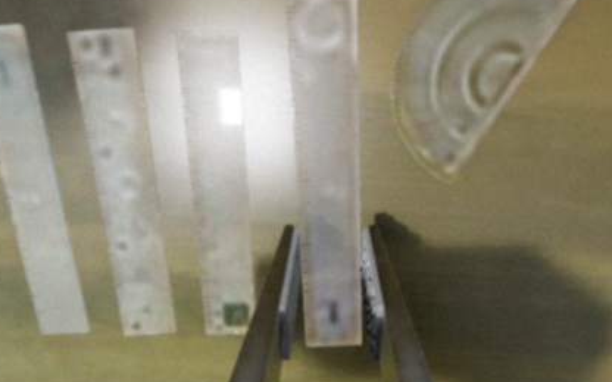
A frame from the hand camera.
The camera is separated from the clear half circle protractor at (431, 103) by 154 mm.
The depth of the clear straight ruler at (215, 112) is 163 mm.
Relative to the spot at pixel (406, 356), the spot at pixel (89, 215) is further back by 101 mm.
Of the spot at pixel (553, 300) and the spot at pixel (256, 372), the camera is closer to the spot at pixel (256, 372).
